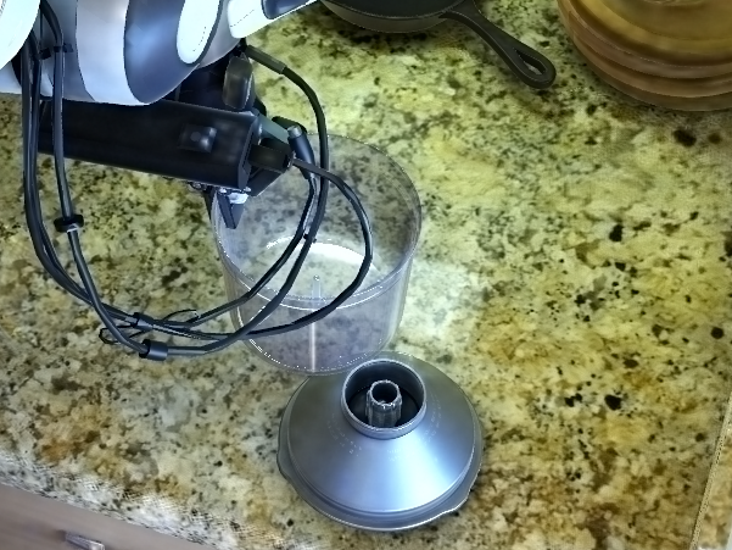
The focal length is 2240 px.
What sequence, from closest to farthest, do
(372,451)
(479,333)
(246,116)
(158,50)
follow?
(158,50), (246,116), (372,451), (479,333)

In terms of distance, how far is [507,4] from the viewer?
1770 millimetres

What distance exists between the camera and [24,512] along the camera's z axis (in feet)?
5.249

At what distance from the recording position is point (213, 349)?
4.201 feet

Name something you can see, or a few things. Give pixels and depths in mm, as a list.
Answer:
- silver conical appliance component [380,460]: 1455 mm
- wooden plate [717,83]: 1683 mm

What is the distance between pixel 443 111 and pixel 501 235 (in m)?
0.122

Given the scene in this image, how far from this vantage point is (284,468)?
1490mm

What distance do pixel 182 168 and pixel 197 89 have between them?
0.233 ft

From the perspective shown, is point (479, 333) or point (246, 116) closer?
point (246, 116)

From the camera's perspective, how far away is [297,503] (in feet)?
4.948

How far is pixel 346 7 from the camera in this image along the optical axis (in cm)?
171.8

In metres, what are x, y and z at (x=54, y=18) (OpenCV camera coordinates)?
(-0.161, -0.132, 1.158)

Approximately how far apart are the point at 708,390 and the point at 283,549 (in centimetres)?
32.3

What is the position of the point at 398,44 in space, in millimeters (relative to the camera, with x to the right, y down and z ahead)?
(25, -178, 1742)

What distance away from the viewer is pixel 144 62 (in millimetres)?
1166

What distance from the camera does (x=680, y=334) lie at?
159.9 centimetres

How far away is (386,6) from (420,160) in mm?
149
